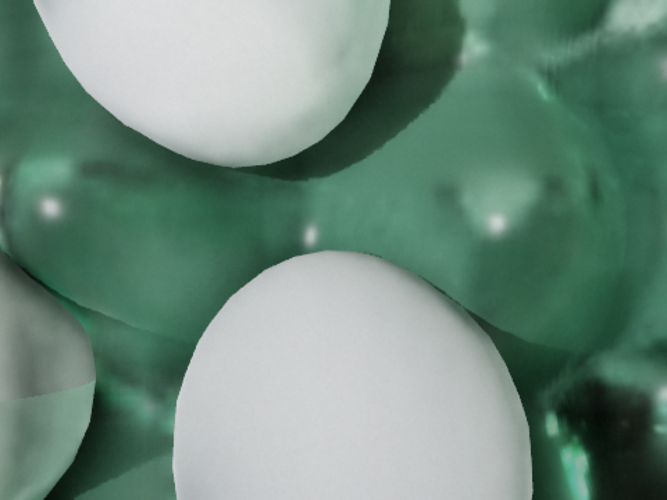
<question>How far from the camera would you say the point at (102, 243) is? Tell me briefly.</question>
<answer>Roughly 4.3 inches.</answer>
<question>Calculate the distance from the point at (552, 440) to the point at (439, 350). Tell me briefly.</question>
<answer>Around 1.6 inches, point to point.</answer>
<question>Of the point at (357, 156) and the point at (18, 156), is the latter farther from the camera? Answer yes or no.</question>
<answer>no</answer>
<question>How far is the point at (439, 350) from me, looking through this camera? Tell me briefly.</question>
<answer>4.1 inches or so.</answer>
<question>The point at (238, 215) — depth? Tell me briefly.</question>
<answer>The depth is 5.0 inches.</answer>
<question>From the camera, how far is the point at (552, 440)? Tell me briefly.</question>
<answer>Roughly 5.4 inches from the viewpoint.</answer>
